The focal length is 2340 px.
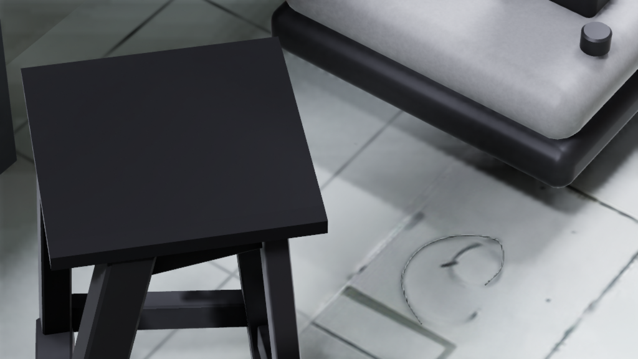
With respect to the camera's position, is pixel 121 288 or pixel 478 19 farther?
pixel 478 19

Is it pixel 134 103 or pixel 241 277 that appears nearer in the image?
pixel 134 103

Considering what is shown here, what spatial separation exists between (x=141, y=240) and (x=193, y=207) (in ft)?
0.217

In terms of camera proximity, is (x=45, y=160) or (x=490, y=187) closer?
(x=45, y=160)

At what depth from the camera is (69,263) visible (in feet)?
7.539

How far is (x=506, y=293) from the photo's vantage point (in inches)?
118.12

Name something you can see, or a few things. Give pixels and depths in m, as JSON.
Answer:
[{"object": "black stool", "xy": [236, 170], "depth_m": 2.372}]

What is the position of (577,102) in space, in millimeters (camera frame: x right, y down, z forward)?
(329, -98, 2979)

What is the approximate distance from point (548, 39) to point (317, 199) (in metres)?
0.781

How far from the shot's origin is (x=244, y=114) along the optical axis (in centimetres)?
242.8

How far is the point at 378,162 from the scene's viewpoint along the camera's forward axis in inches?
124.54

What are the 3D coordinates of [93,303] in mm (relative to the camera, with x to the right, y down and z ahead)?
(-228, 125, 2366)

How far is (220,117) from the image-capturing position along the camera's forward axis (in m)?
2.425

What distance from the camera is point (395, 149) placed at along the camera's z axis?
318.0 centimetres

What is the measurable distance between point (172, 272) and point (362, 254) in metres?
0.247

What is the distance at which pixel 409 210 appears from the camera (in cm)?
310.1

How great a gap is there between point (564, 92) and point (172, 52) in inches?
26.40

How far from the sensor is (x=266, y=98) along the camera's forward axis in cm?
244.5
